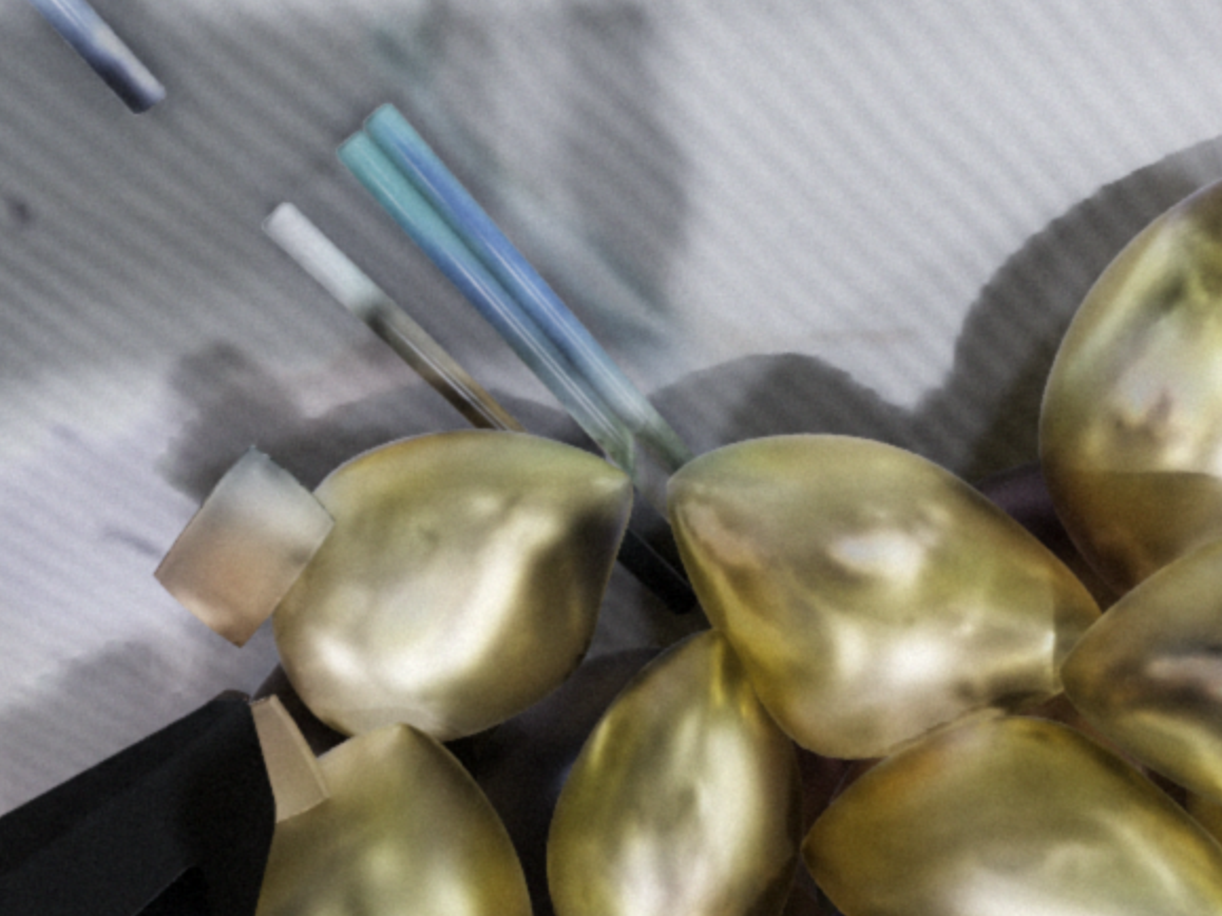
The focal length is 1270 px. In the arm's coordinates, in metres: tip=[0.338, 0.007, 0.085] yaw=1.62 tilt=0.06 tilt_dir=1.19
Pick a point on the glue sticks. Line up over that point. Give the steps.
Glue sticks: at (532, 296)
Spot straight below the gripper: (690, 195)
Offset right in the picture ≈ -0.033 m
Offset up in the picture ≈ -0.017 m
Picture right, in the arm's axes = (cos(yaw), sin(yaw)) = (cos(1.62), sin(1.62)) = (-0.049, 0.999)
Picture up, in the arm's axes = (-sin(yaw), cos(yaw)) = (-0.999, -0.049)
Move = offset right * picture right + offset up * picture up = -0.033 * (-0.049, 0.999) + (-0.017) * (-0.999, -0.049) = (0.019, -0.032) m
New position = tip + move = (0.338, 0.007) + (0.019, -0.032) = (0.357, -0.025) m
Length of the move = sqrt(0.019^2 + (-0.032)^2) = 0.037 m
Lined up before moving (within 0.02 m)? 0.037 >= 0.02, so no
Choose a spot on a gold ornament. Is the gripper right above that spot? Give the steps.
Gold ornament: at (465, 562)
Spot straight below the gripper: (690, 195)
Offset right in the picture ≈ -0.046 m
Offset up in the picture ≈ -0.055 m
Picture right, in the arm's axes = (cos(yaw), sin(yaw)) = (cos(1.62), sin(1.62)) = (-0.049, 0.999)
Picture up, in the arm's axes = (-sin(yaw), cos(yaw)) = (-0.999, -0.049)
Move = offset right * picture right + offset up * picture up = -0.046 * (-0.049, 0.999) + (-0.055) * (-0.999, -0.049) = (0.057, -0.043) m
New position = tip + move = (0.338, 0.007) + (0.057, -0.043) = (0.395, -0.036) m
Length of the move = sqrt(0.057^2 + (-0.043)^2) = 0.071 m
Lined up (within 0.02 m)? 0.071 >= 0.02, so no
